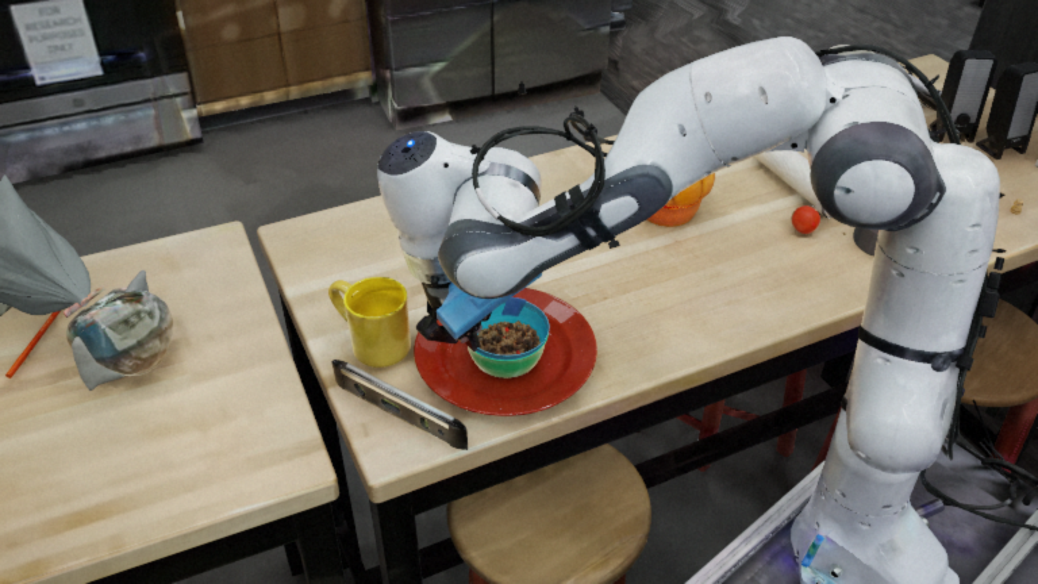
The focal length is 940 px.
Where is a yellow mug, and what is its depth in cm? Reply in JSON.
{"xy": [375, 302], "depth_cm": 135.7}
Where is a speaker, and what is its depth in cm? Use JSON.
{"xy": [1006, 125], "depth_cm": 171.4}
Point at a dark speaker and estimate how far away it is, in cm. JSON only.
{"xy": [965, 73], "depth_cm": 172.3}
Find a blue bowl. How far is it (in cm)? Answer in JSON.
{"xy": [508, 310], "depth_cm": 136.7}
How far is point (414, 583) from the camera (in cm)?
139.2
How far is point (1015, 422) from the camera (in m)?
1.867
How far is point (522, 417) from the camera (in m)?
1.270
